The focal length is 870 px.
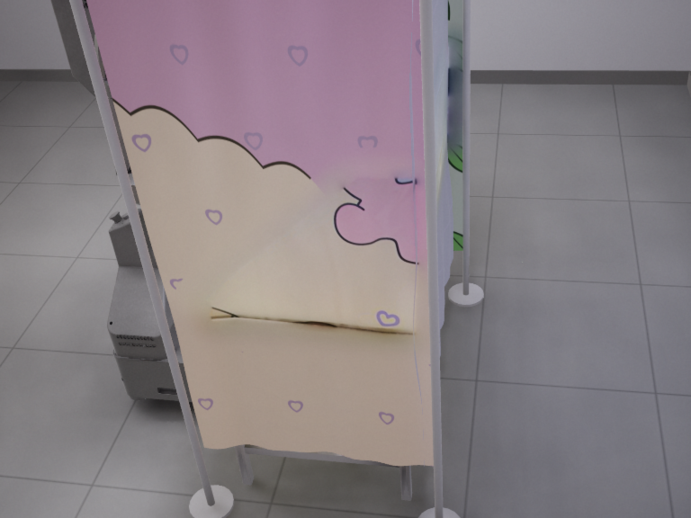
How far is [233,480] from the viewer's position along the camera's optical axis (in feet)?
9.144

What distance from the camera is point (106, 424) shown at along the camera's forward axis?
303.0cm

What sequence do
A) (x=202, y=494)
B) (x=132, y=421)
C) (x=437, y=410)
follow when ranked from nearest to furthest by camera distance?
(x=437, y=410) → (x=202, y=494) → (x=132, y=421)

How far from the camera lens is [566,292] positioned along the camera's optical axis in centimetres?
340.6

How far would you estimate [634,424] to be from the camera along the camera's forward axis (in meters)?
2.840

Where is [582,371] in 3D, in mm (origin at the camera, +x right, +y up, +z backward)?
(833, -397, -3052)

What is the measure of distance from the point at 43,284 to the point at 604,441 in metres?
2.371

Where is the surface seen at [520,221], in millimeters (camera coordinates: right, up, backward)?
(770, 164, -3820)

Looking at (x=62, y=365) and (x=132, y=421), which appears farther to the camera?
(x=62, y=365)

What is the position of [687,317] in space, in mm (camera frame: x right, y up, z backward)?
(1274, -219, -3233)

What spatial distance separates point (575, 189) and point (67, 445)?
2.447 metres

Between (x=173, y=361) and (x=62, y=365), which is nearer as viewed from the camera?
(x=173, y=361)

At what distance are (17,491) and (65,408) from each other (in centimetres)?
36.8

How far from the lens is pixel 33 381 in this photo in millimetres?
3239

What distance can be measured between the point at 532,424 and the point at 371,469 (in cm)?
55.9

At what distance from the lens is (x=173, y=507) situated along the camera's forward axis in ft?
8.925

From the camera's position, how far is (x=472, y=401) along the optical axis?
9.779 feet

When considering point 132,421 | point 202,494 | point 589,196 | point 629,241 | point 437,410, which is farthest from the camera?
point 589,196

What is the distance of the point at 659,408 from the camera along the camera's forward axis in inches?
113.68

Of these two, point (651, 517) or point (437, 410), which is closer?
point (437, 410)

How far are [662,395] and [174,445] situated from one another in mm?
1658

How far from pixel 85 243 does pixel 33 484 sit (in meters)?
1.389

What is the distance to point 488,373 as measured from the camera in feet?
10.114
